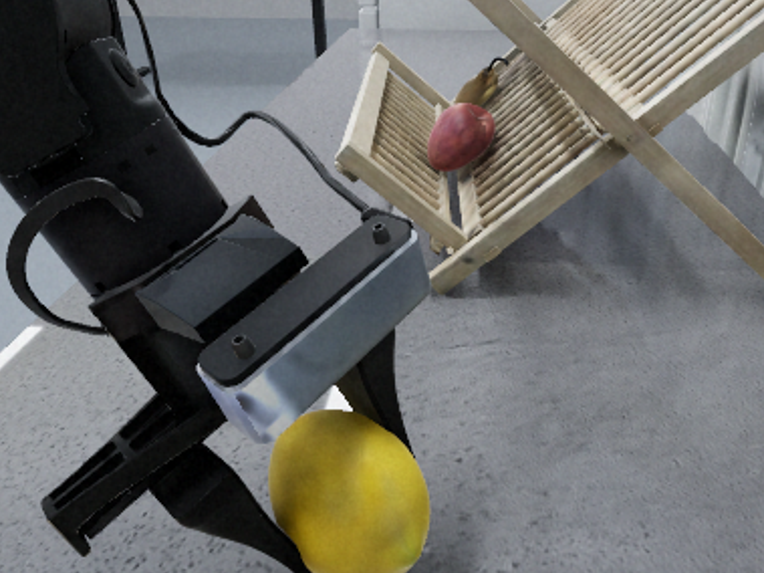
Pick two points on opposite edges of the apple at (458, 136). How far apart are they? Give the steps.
Real span: about 7.5 cm
Opposite edges: (430, 165), (485, 110)
Apparent span = sqrt((485 - 430)^2 + (165 - 110)^2) = 78 px
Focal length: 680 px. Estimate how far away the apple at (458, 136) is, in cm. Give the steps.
Distance = focal length * real span / apparent span = 680 * 7.5 / 78 = 65.4 cm
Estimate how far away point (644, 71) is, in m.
0.534
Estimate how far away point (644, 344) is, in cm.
49.1
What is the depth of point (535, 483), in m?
0.375
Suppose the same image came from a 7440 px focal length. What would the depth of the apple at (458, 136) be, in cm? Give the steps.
Distance = focal length * real span / apparent span = 7440 * 7.5 / 78 = 715.4 cm
